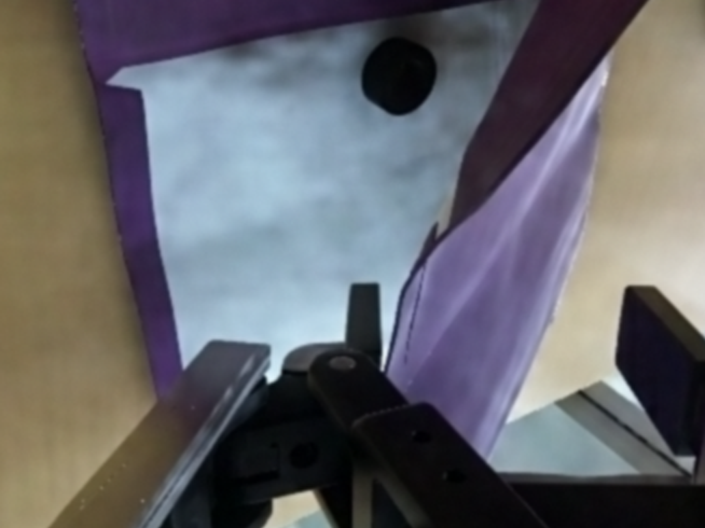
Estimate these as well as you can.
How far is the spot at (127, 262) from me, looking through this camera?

Along the camera's viewing axis, the spot at (127, 262) is 22 centimeters out.

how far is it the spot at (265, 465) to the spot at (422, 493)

From the spot at (265, 465) to the spot at (422, 493) it is 4 centimeters.

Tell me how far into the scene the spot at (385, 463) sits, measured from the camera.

The estimated depth of the spot at (385, 463) from the camera is 9 centimeters.

